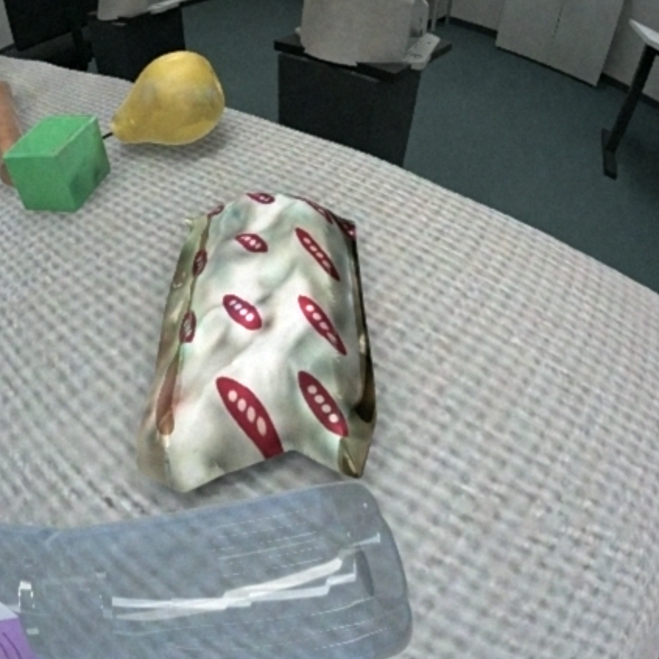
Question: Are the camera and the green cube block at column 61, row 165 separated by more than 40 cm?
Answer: No.

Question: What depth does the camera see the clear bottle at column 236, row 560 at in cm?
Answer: It's roughly 9.5 cm from the lens.

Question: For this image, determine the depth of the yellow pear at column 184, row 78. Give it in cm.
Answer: The yellow pear at column 184, row 78 sits about 23.9 cm away.

